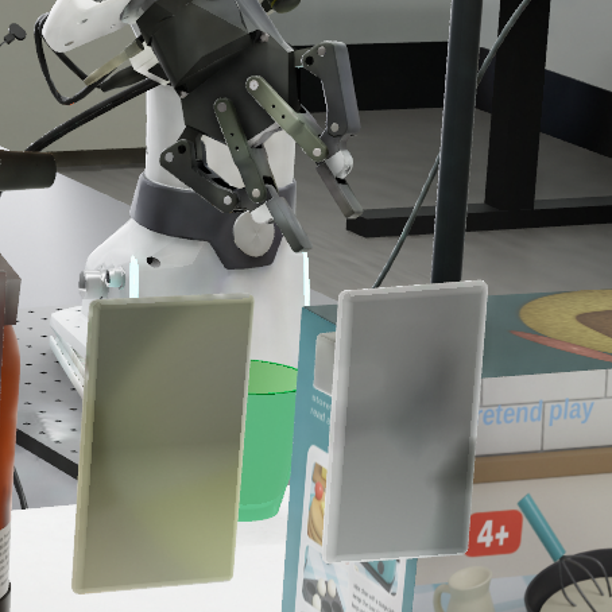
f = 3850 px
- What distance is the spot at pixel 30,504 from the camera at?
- ~2.65 m
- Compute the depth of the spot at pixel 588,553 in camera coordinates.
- ~1.66 m
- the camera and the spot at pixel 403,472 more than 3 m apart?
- No
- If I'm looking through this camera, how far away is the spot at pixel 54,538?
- ~2.14 m
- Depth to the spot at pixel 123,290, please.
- ~2.86 m
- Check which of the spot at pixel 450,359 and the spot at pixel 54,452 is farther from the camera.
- The spot at pixel 54,452
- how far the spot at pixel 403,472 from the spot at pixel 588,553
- ~0.15 m
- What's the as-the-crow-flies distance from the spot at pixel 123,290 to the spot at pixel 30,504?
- ~0.26 m
